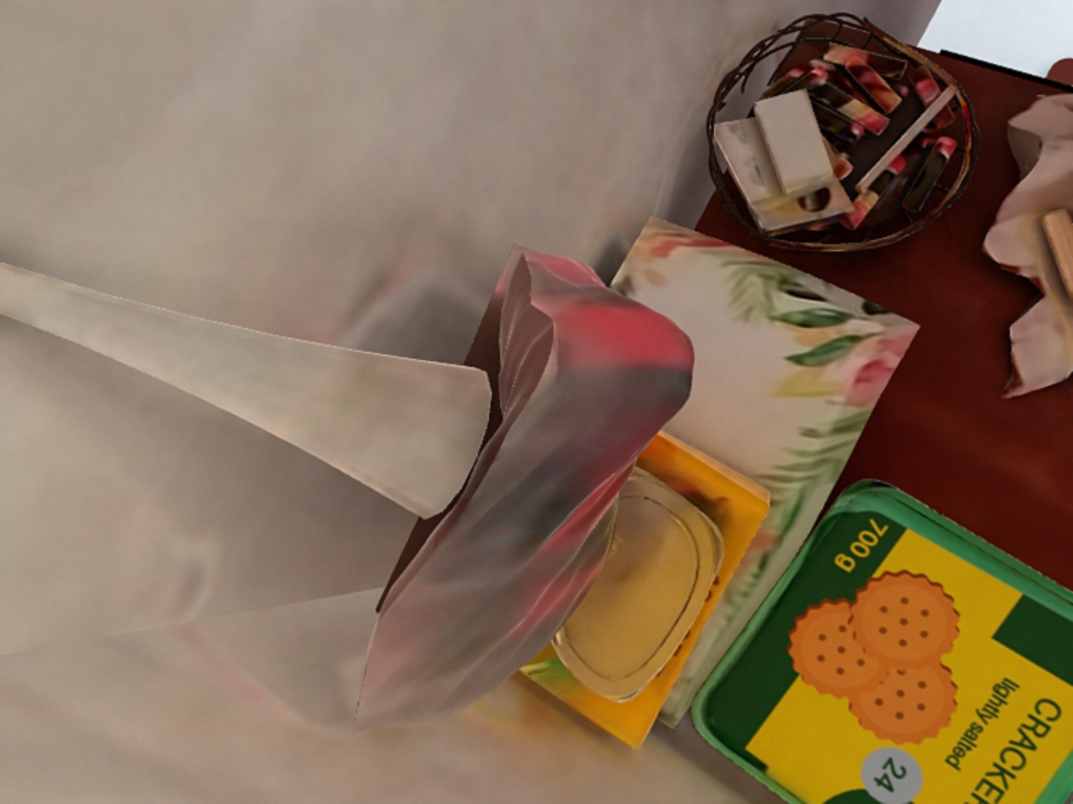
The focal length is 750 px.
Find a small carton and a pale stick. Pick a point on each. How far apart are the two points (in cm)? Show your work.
Small carton: at (827, 203), depth: about 56.4 cm
Pale stick: at (935, 110), depth: about 54.7 cm
Offset in the image plane: about 9.5 cm
Depth offset = 56.4 - 54.7 = 1.7 cm
Straight-line distance = sqrt(offset in the image plane^2 + depth offset^2) = sqrt(9.5^2 + 1.7^2) = 9.7 cm
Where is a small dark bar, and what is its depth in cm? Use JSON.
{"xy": [825, 122], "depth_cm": 58.0}
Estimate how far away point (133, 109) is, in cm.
22.3
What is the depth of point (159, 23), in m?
0.218
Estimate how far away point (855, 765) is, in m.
0.459
